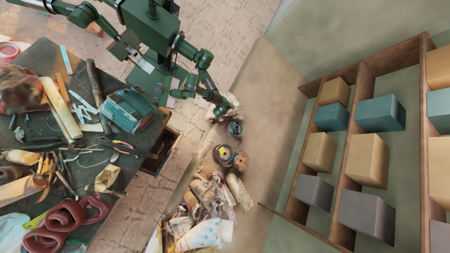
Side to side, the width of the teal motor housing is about 0.272 meters.
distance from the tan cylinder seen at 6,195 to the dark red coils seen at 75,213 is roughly 0.255 meters
